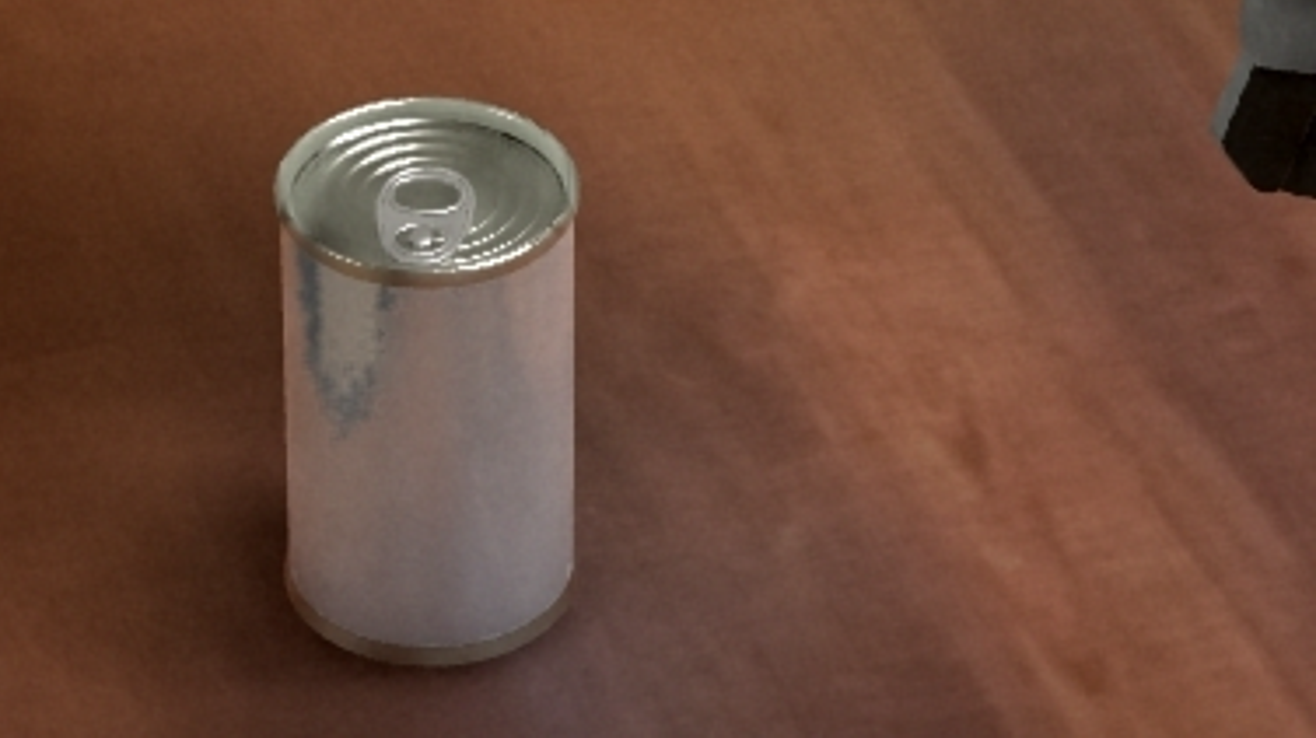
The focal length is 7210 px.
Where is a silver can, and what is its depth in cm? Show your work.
Pixel: (383, 194)
Opposite edges: (427, 98), (427, 667)
Span in the image = 667 - 98 = 569 px
True span: about 10.2 cm
Depth = focal length * true span / span in the image = 7210 * 10.2 / 569 = 129.2 cm
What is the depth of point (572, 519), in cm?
130.7
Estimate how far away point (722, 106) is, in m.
1.440
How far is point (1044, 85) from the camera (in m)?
1.445
